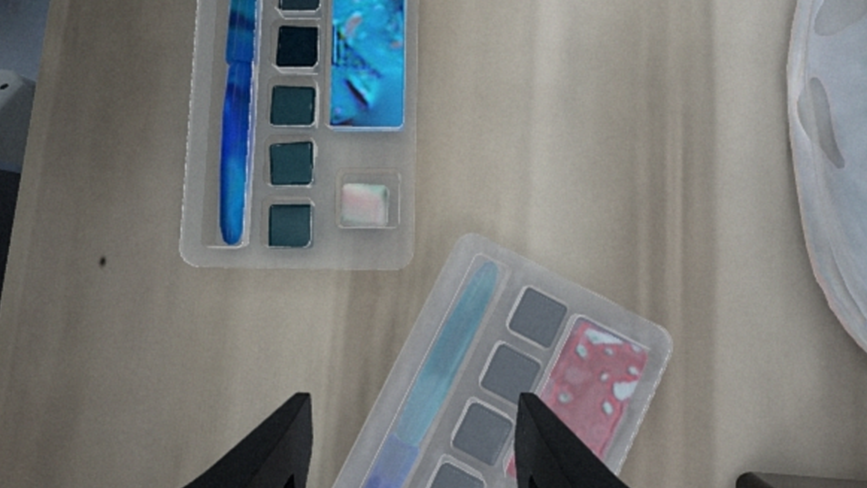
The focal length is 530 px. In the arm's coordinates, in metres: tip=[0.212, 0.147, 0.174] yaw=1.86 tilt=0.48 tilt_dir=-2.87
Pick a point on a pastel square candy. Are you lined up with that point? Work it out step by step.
Pastel square candy: pixel (355, 211)
Spot straight below the gripper: (417, 330)
Gap right in the picture ≈ -0.030 m
Gap up in the picture ≈ 0.051 m
Picture right, in the arm's axes = (cos(yaw), sin(yaw)) = (cos(1.86), sin(1.86)) = (-0.285, 0.958)
Picture up, in the arm's axes = (-sin(yaw), cos(yaw)) = (-0.958, -0.285)
Move = gap right · picture right + gap up · picture up = -0.030 · (-0.285, 0.958) + 0.051 · (-0.958, -0.285) = (-0.040, -0.043) m
Target = tip + move = (0.212, 0.147) + (-0.040, -0.043) = (0.172, 0.104) m
Length of the move = √((-0.040)² + (-0.043)²) = 0.059 m
Lined up (within 0.02 m)? 0.059 ≥ 0.02, so no
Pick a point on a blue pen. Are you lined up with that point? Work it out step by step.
Blue pen: pixel (235, 190)
Spot straight below the gripper: (417, 330)
Gap right in the picture ≈ -0.084 m
Gap up in the picture ≈ 0.057 m
Picture right, in the arm's axes = (cos(yaw), sin(yaw)) = (cos(1.86), sin(1.86)) = (-0.285, 0.958)
Picture up, in the arm's axes = (-sin(yaw), cos(yaw)) = (-0.958, -0.285)
Move = gap right · picture right + gap up · picture up = -0.084 · (-0.285, 0.958) + 0.057 · (-0.958, -0.285) = (-0.031, -0.097) m
Target = tip + move = (0.212, 0.147) + (-0.031, -0.097) = (0.181, 0.050) m
Length of the move = √((-0.031)² + (-0.097)²) = 0.102 m
Lined up (within 0.02 m)? 0.102 ≥ 0.02, so no
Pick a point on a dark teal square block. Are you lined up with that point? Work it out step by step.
Dark teal square block: pixel (287, 164)
Spot straight below the gripper: (417, 330)
Gap right in the picture ≈ -0.063 m
Gap up in the picture ≈ 0.070 m
Picture right, in the arm's axes = (cos(yaw), sin(yaw)) = (cos(1.86), sin(1.86)) = (-0.285, 0.958)
Picture up, in the arm's axes = (-sin(yaw), cos(yaw)) = (-0.958, -0.285)
Move = gap right · picture right + gap up · picture up = -0.063 · (-0.285, 0.958) + 0.070 · (-0.958, -0.285) = (-0.049, -0.080) m
Target = tip + move = (0.212, 0.147) + (-0.049, -0.080) = (0.163, 0.067) m
Length of the move = √((-0.049)² + (-0.080)²) = 0.094 m
Lined up (within 0.02 m)? 0.094 ≥ 0.02, so no
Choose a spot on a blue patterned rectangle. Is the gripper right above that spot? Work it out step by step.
Blue patterned rectangle: pixel (378, 45)
Spot straight below the gripper: (417, 330)
Gap right in the picture ≈ -0.024 m
Gap up in the picture ≈ 0.129 m
Picture right, in the arm's axes = (cos(yaw), sin(yaw)) = (cos(1.86), sin(1.86)) = (-0.285, 0.958)
Picture up, in the arm's axes = (-sin(yaw), cos(yaw)) = (-0.958, -0.285)
Move = gap right · picture right + gap up · picture up = -0.024 · (-0.285, 0.958) + 0.129 · (-0.958, -0.285) = (-0.117, -0.060) m
Target = tip + move = (0.212, 0.147) + (-0.117, -0.060) = (0.095, 0.087) m
Length of the move = √((-0.117)² + (-0.060)²) = 0.131 m
Lined up (within 0.02 m)? 0.131 ≥ 0.02, so no
